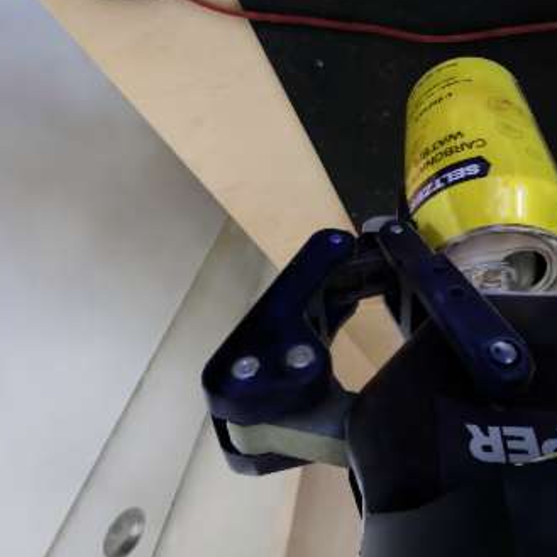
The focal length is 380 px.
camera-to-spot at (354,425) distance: 7.2 cm
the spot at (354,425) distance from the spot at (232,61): 29.3 cm
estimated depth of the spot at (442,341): 7.8 cm
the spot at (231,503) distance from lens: 78.8 cm
